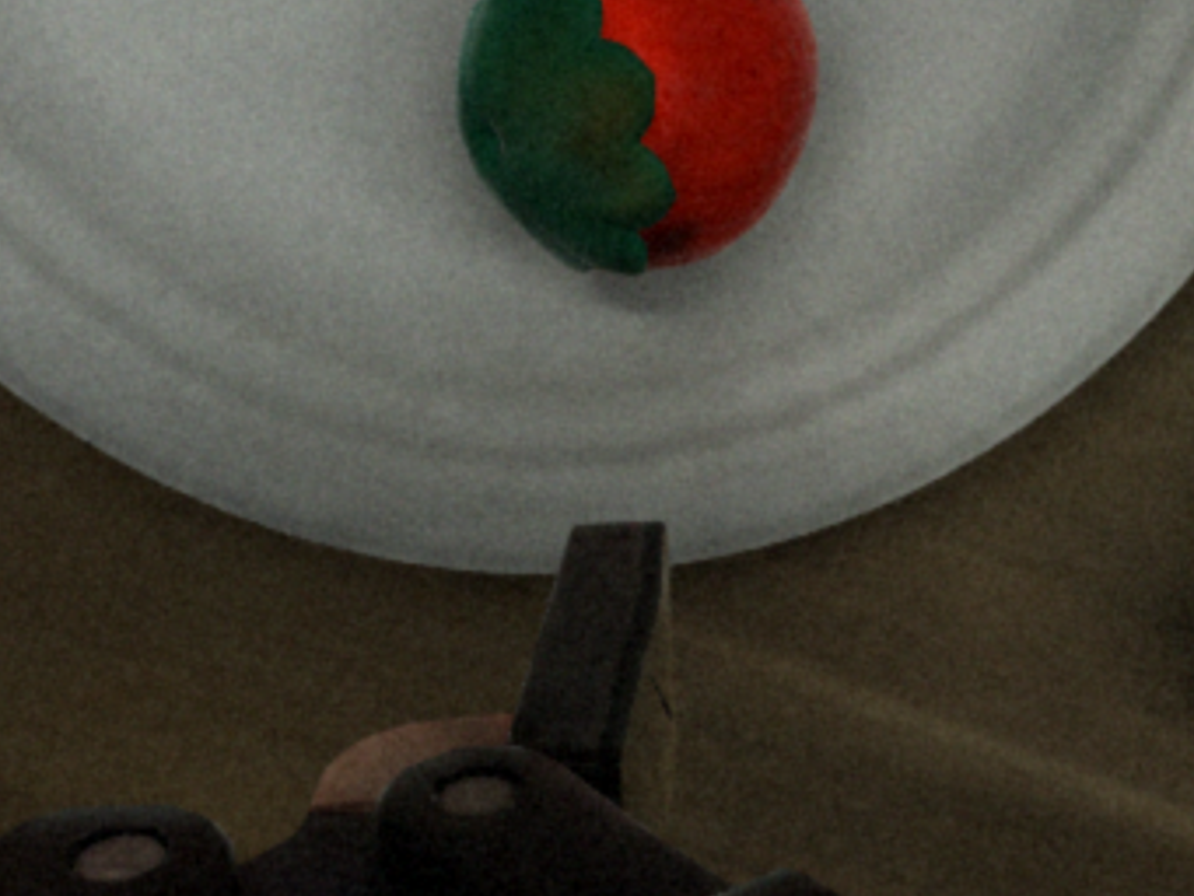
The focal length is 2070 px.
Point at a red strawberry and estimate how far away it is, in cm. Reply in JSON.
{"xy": [572, 113], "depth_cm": 24.1}
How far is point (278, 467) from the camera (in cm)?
28.1
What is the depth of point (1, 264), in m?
0.27
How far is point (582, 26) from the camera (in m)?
0.24
